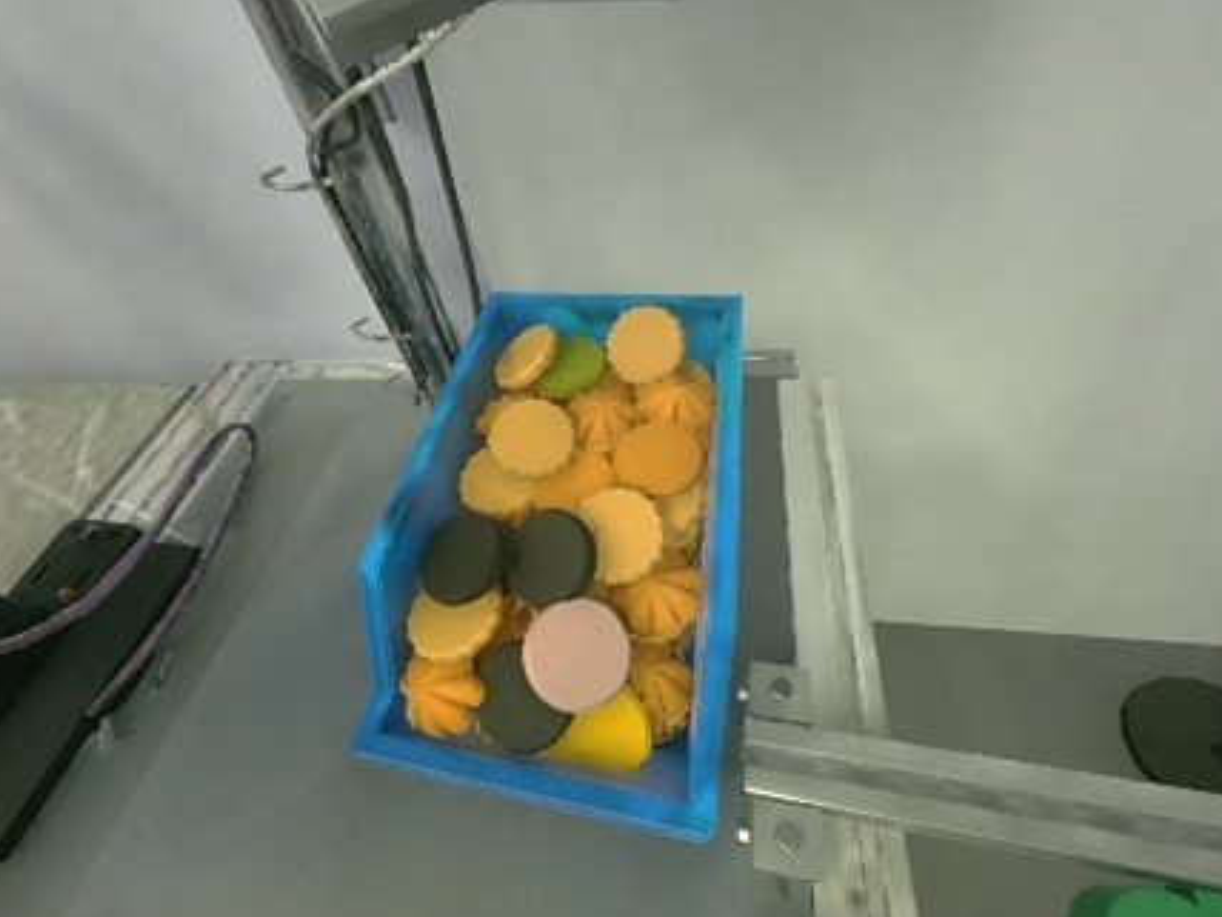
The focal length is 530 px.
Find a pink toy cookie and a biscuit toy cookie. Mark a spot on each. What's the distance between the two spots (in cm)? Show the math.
Pink toy cookie: pixel (589, 669), depth ≈ 21.9 cm
Biscuit toy cookie: pixel (526, 355), depth ≈ 30.7 cm
Gap in the image plane ≈ 14.9 cm
Depth gap = 30.7 - 21.9 = 8.8 cm
Distance = sqrt(gap in the image plane^2 + depth gap^2) = sqrt(14.9^2 + 8.8^2) = 17.3 cm
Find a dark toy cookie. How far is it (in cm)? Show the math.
Pixel: (546, 541)
Edge pixels: (551, 508), (551, 604)
Size in the image = 604 - 508 = 96 px
True size ≈ 4.2 cm
Distance = focal length * true size / size in the image = 530 * 4.2 / 96 = 23.2 cm
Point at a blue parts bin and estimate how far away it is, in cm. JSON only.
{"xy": [709, 324], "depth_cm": 30.6}
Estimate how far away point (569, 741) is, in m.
0.23
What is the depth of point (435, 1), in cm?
9.2
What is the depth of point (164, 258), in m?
0.46
